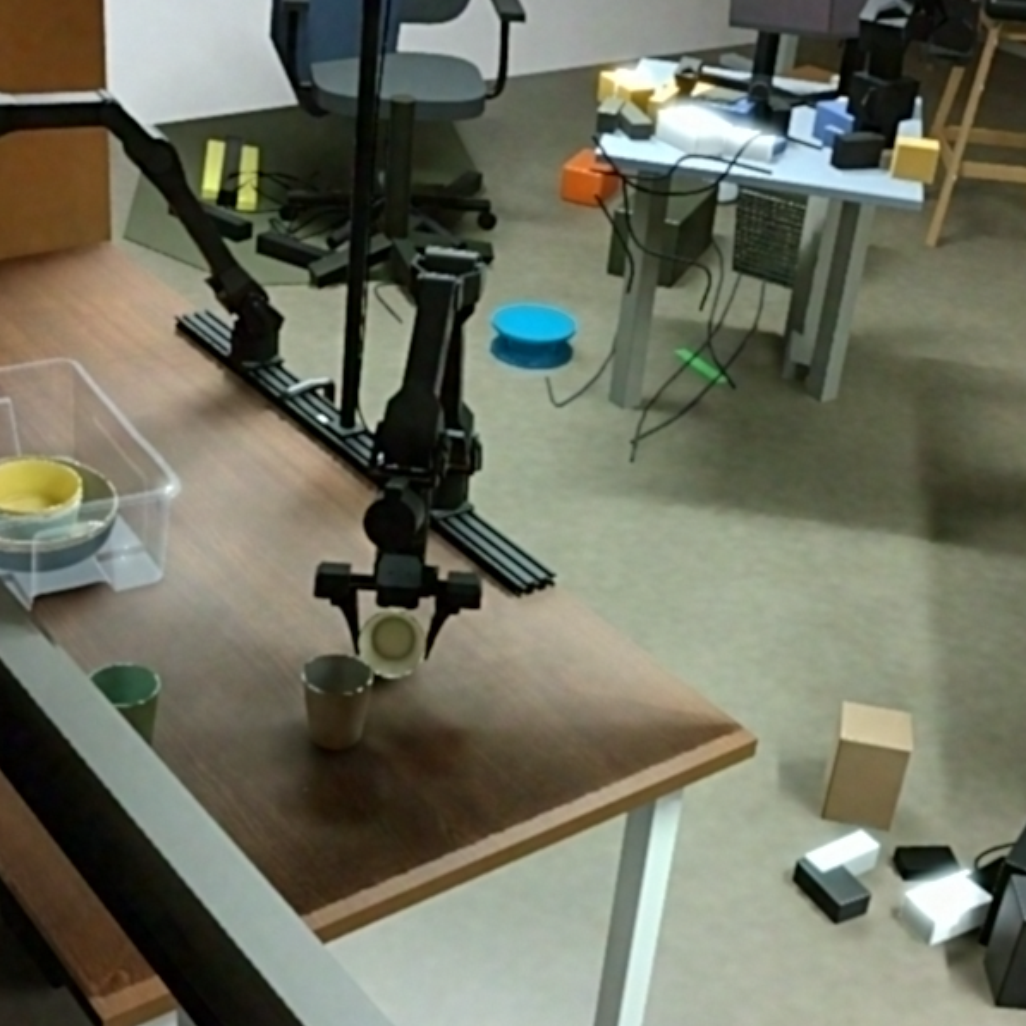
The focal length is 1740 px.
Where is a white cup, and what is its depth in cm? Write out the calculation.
Location: (397, 650)
Opposite edges: (369, 620), (415, 666)
Span in the image = sqrt((415 - 369)**2 + (666 - 620)**2) = 65 px
Physical span ~ 7.8 cm
Distance from the camera = focal length * physical span / span in the image = 1740 * 7.8 / 65 = 208.8 cm
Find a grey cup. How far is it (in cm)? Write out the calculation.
Location: (332, 726)
Opposite edges: (337, 653), (337, 749)
Span in the image = 749 - 653 = 96 px
Physical span ~ 10.4 cm
Distance from the camera = focal length * physical span / span in the image = 1740 * 10.4 / 96 = 188.5 cm
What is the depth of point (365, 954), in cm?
267.5
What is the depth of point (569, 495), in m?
3.928
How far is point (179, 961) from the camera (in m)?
1.077
